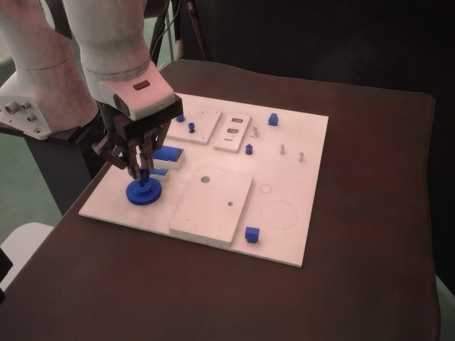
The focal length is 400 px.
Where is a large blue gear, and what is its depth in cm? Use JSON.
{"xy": [151, 193], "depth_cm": 70.0}
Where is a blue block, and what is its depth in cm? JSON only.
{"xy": [253, 233], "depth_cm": 61.5}
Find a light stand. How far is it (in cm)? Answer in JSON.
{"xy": [161, 19], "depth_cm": 103.9}
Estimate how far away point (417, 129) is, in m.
0.83
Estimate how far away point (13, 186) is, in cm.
175.4
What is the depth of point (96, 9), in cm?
43.4
